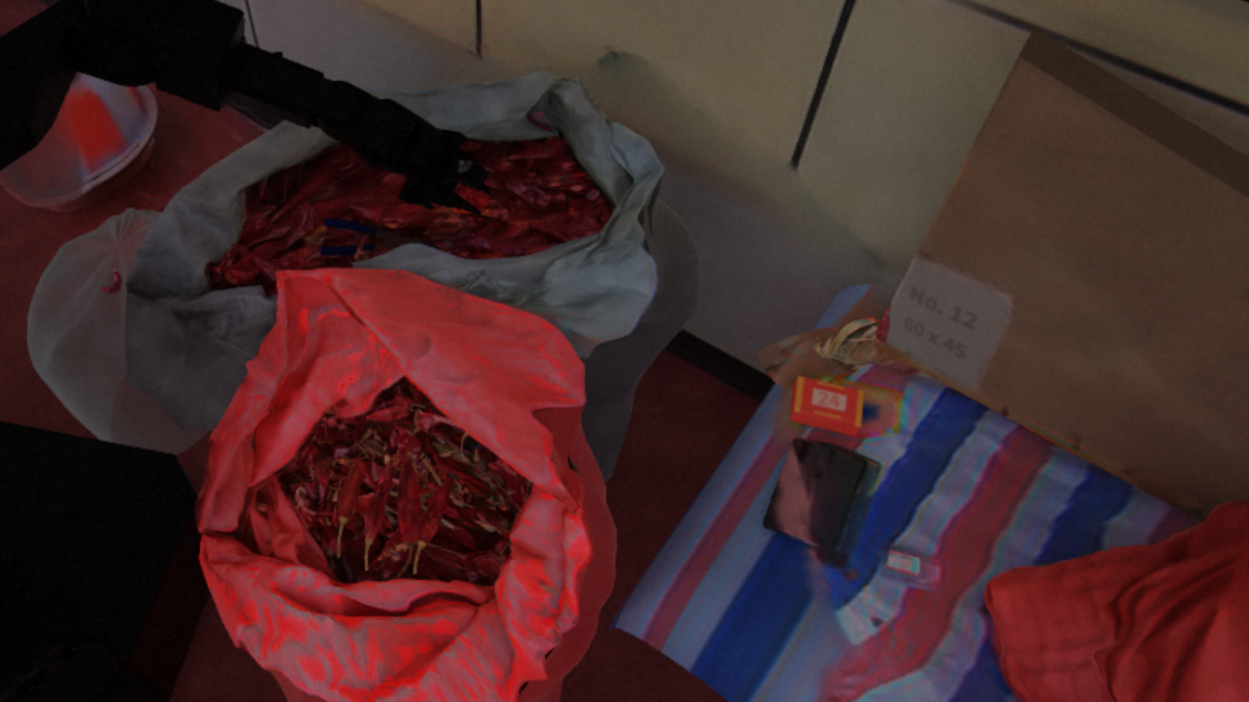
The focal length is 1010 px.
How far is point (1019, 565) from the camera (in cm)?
127.2
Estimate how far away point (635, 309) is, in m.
1.233
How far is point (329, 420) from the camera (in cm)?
123.9
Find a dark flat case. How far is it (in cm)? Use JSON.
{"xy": [835, 483], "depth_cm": 132.3}
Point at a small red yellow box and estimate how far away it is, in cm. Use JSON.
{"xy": [832, 399], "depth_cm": 136.7}
